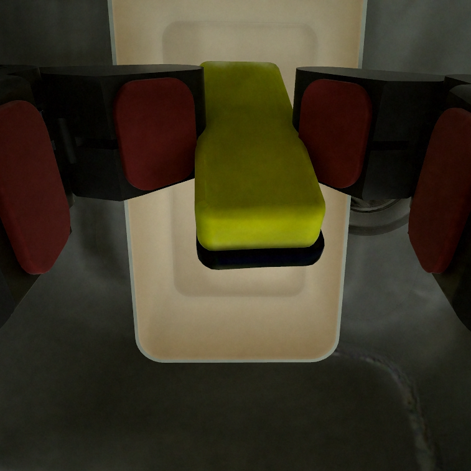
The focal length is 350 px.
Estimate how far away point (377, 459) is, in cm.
22.6
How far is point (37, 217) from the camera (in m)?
0.075
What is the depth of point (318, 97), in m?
0.120
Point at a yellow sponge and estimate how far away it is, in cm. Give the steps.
Location: (261, 226)
Endpoints: (194, 165), (312, 165)
Span in pixels = 312 - 194 = 118 px
Physical span ~ 4.0 cm
Depth = focal length * physical span / span in pixels = 350 * 4.0 / 118 = 11.9 cm
